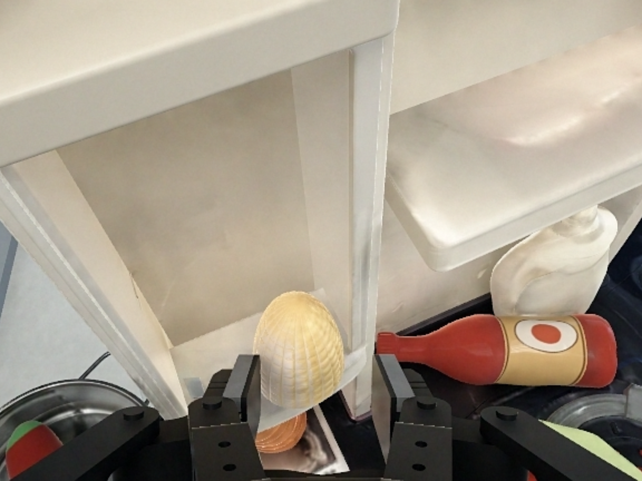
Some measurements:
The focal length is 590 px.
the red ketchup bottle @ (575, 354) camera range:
0.26 m
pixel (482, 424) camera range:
0.14 m
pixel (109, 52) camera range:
0.08 m
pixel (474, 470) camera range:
0.14 m
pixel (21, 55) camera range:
0.08 m
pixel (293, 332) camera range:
0.18 m
